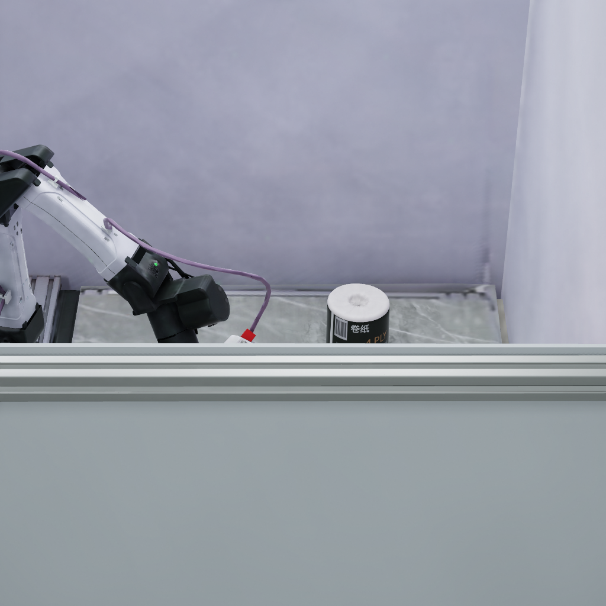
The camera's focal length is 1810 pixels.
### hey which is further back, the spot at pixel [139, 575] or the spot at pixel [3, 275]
spot at pixel [3, 275]

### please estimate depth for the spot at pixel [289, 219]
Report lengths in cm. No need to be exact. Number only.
303

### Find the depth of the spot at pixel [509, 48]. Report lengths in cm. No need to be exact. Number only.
281

